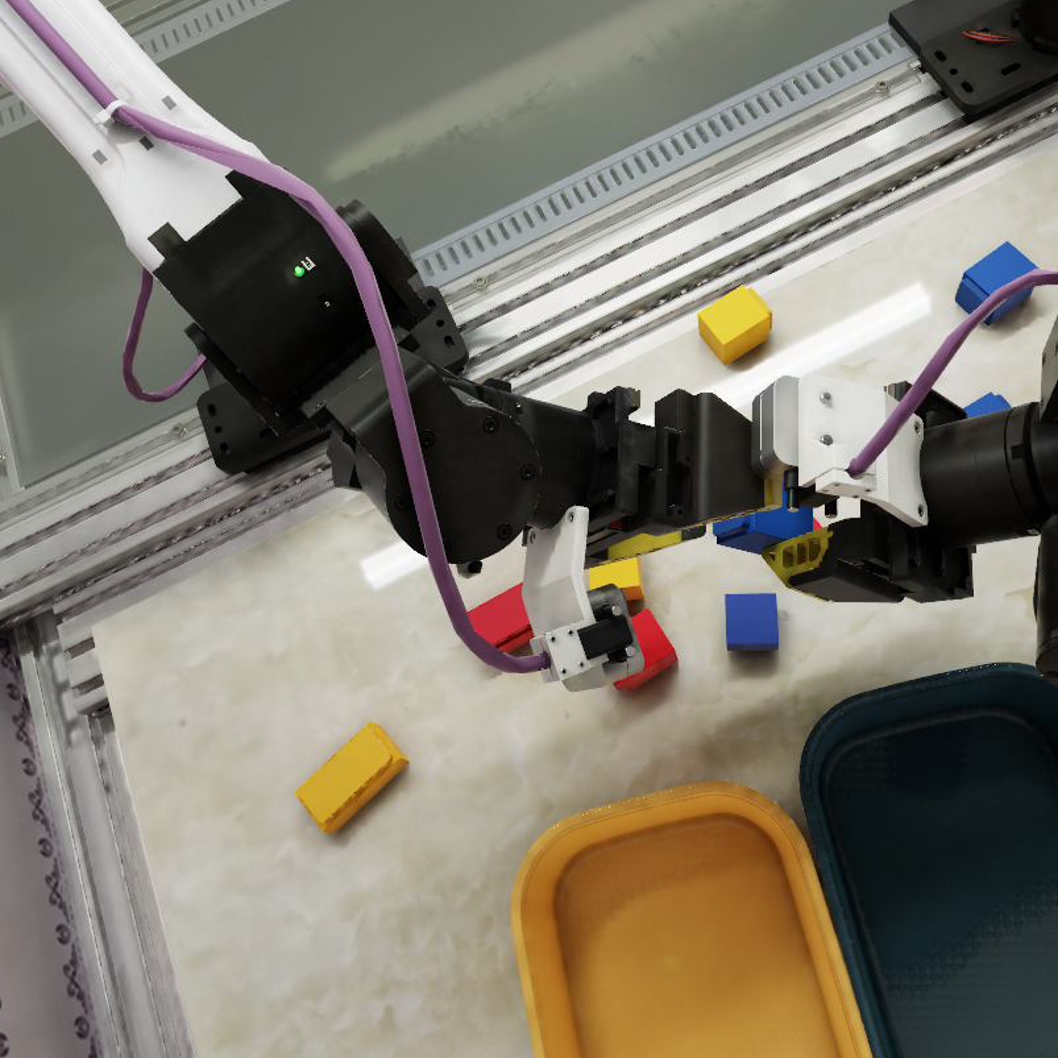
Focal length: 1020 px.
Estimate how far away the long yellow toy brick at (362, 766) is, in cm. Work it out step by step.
Actual span ≈ 6.6 cm
Edge pixels: (311, 815), (392, 739)
Span in pixels = √((392 - 311)² + (815 - 739)²) = 111 px
Depth = focal length × actual span / span in pixels = 1020 × 6.6 / 111 = 60.6 cm
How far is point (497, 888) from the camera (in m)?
0.620
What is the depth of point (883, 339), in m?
0.719
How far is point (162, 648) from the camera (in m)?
0.717
